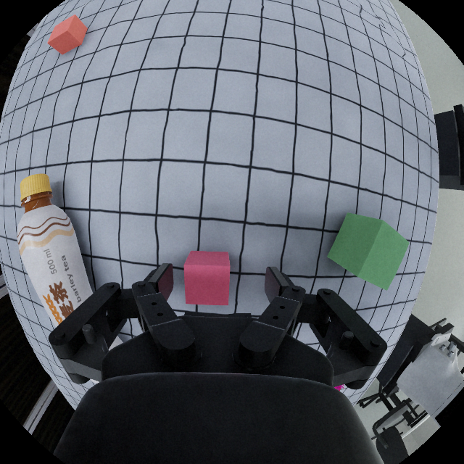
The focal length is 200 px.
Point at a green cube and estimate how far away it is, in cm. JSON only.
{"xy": [368, 261], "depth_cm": 12.8}
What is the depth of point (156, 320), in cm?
6.6
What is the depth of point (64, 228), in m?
0.130
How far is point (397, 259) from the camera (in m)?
0.130
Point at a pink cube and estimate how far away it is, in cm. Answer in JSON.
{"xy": [203, 279], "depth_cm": 14.0}
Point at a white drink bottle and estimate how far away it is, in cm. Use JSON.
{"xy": [49, 244], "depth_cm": 11.2}
